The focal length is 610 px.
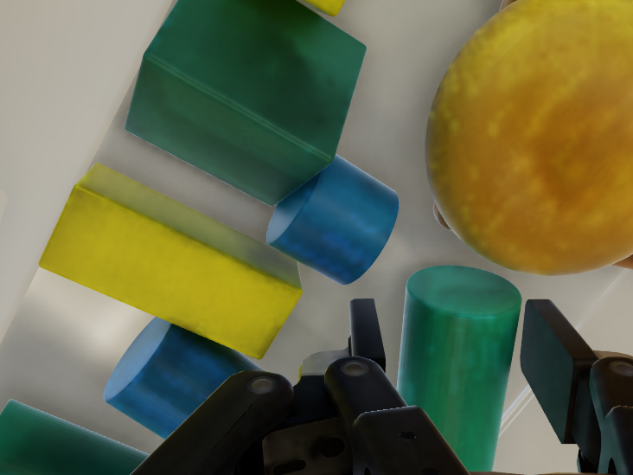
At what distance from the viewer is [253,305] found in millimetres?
156

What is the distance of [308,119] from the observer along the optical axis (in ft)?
0.430

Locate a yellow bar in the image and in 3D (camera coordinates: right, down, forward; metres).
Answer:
(176,286), at (-0.035, 0.012, 0.152)

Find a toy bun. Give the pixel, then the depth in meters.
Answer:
(604, 172), 0.132 meters

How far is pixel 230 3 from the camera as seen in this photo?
0.136 m

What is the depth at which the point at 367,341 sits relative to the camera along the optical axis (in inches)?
5.51

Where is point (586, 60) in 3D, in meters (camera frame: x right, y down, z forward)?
(0.056, -0.037, 0.126)

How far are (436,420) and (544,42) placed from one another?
0.099 metres

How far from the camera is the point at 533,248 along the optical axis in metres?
0.143

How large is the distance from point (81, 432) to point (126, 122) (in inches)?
3.59

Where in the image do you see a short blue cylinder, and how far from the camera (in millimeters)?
(324, 209), 140 millimeters

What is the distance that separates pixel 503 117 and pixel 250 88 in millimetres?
54

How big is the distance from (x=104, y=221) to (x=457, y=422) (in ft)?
0.343

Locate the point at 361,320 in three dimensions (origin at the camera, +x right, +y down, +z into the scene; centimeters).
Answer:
(1.1, 2.1, 15.1)

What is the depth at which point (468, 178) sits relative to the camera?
5.43 inches

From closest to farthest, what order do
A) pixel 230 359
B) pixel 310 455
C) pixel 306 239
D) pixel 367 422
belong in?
1. pixel 367 422
2. pixel 310 455
3. pixel 306 239
4. pixel 230 359

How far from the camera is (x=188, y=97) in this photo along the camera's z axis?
0.415 ft

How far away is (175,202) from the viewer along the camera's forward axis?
0.532 ft

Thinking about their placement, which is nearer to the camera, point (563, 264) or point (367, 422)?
point (367, 422)

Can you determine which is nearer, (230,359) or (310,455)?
(310,455)

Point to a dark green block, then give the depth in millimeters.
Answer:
[248, 73], 129 millimeters
